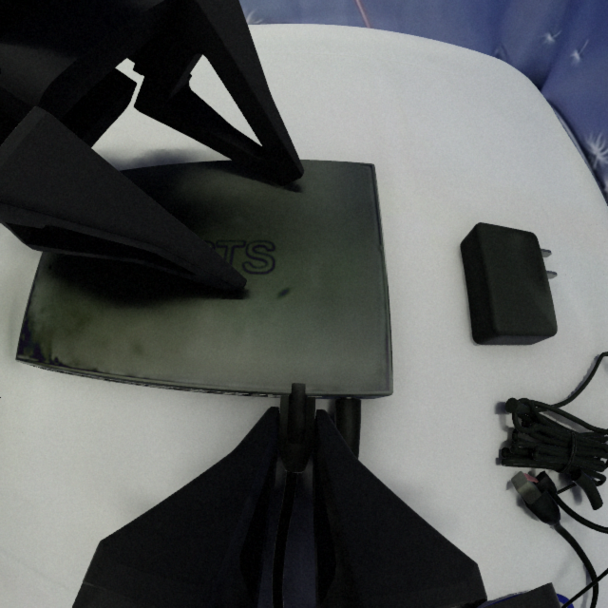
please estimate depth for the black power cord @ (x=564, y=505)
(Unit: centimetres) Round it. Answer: Approx. 8 centimetres.
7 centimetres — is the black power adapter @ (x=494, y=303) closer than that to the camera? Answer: No.
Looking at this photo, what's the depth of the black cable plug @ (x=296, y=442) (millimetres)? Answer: Approx. 95 millimetres.
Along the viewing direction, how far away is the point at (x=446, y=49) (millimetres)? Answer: Approx. 230 millimetres.
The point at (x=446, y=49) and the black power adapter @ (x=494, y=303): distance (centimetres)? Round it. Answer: Approx. 30 centimetres.
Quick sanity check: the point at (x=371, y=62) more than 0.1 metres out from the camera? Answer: Yes.
